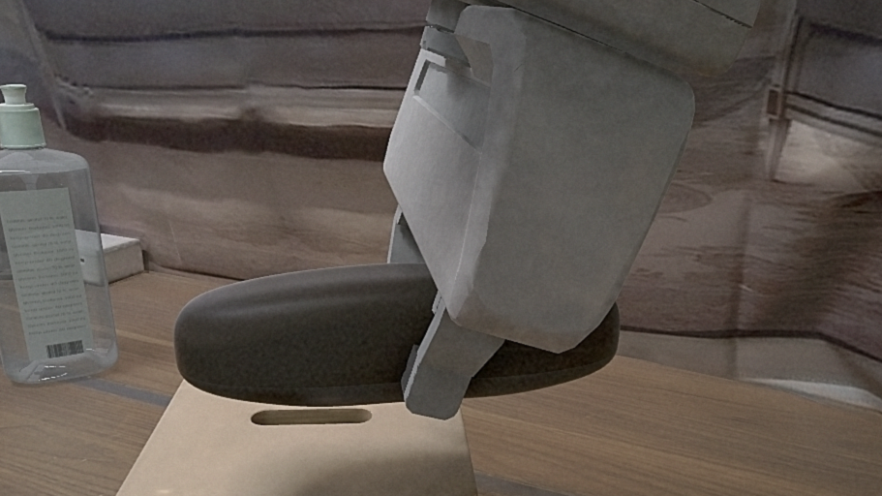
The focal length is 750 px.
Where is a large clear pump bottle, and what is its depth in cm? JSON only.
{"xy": [57, 274], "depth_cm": 61.8}
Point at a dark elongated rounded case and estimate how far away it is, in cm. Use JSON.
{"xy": [307, 328], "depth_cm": 24.4}
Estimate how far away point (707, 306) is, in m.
0.688
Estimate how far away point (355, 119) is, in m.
0.699
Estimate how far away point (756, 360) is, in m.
0.686
